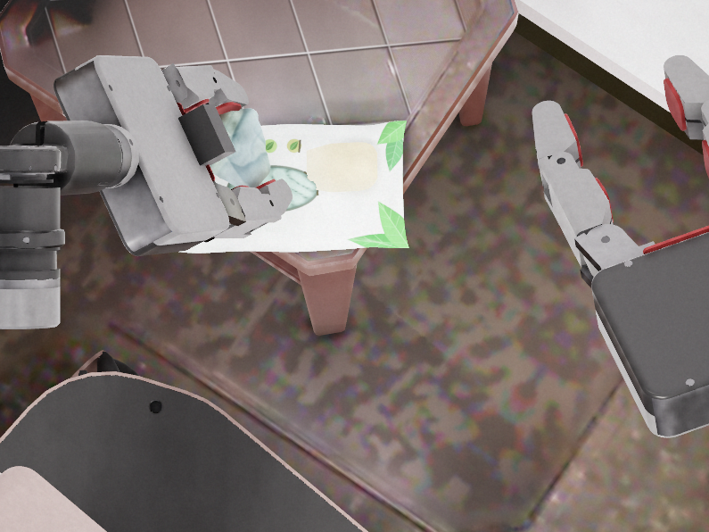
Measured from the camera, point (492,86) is 3.05 m away.
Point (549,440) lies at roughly 3.00 m from the camera.
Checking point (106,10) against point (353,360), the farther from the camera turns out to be point (353,360).
